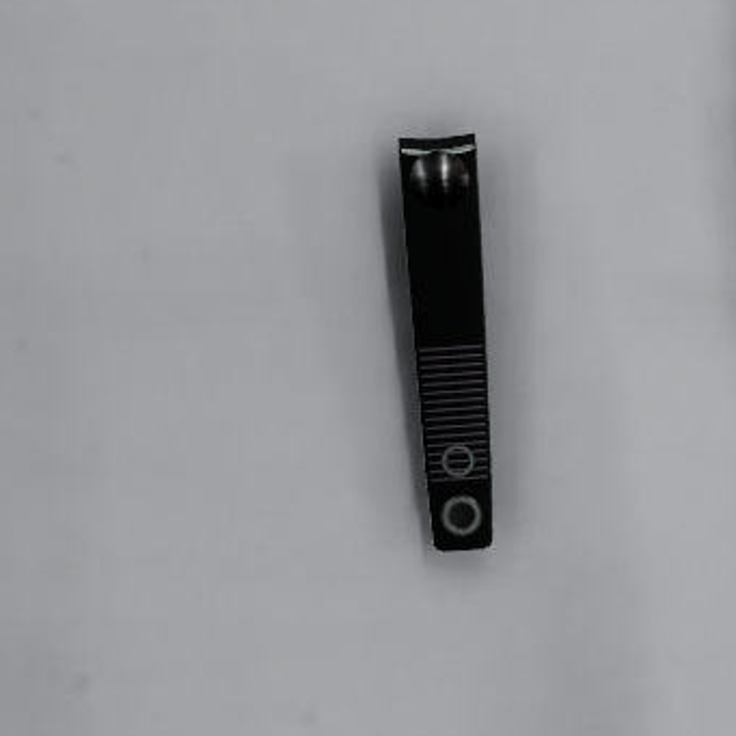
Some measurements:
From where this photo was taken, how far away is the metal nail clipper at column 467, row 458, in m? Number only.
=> 0.184
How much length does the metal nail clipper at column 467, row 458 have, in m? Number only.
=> 0.056
